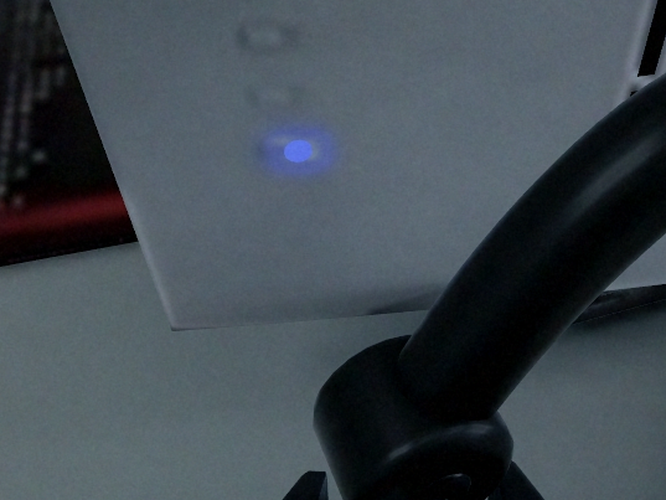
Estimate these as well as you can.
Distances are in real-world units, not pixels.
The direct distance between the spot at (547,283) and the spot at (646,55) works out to 11.3 centimetres.
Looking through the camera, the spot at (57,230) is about 35.7 centimetres away.
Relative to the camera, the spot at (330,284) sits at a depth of 20.8 centimetres.
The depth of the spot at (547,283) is 6.0 centimetres.
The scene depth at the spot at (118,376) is 30.2 centimetres.
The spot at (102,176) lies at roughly 38.1 centimetres from the camera.
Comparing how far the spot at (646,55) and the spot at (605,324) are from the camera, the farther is the spot at (605,324).
